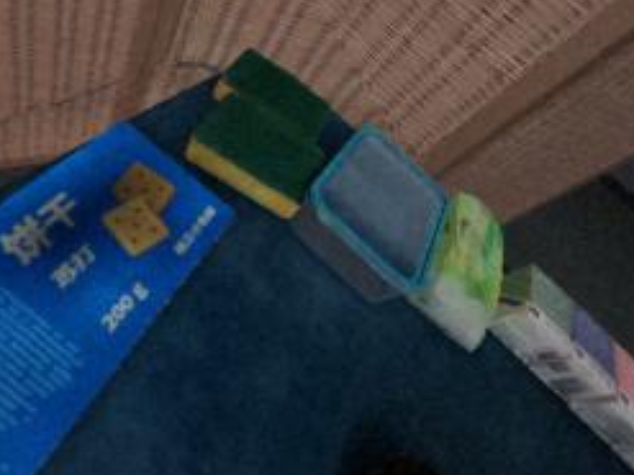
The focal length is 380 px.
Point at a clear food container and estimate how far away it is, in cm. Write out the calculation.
Location: (322, 242)
Edges: (297, 210), (385, 300)
Size in the image = sqrt((385 - 297)^2 + (300 - 210)^2) = 126 px
True size: about 10.1 cm
Depth = focal length * true size / size in the image = 380 * 10.1 / 126 = 30.5 cm
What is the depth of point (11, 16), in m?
0.64
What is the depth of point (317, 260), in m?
0.33
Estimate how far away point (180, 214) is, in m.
0.23
